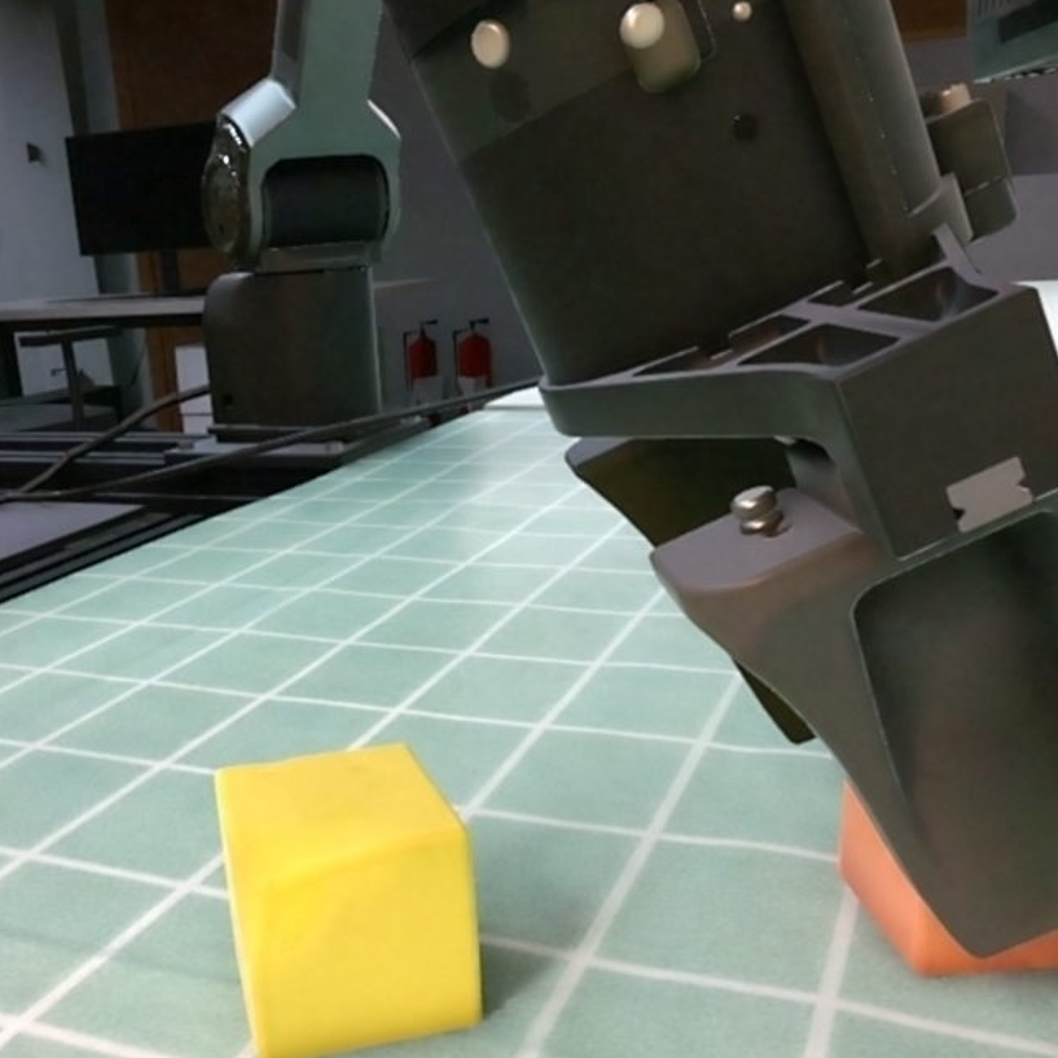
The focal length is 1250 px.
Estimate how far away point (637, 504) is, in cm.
22.7
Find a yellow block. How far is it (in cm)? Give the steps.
Pixel: (326, 835)
Opposite edges: (332, 751), (374, 1044)
Apparent size = sqrt((374 - 332)**2 + (1044 - 751)**2) = 296 px
Actual size ~ 4.6 cm
Depth = focal length * actual size / apparent size = 1250 * 4.6 / 296 = 19.4 cm
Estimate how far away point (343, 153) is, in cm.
65.7
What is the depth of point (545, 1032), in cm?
18.7
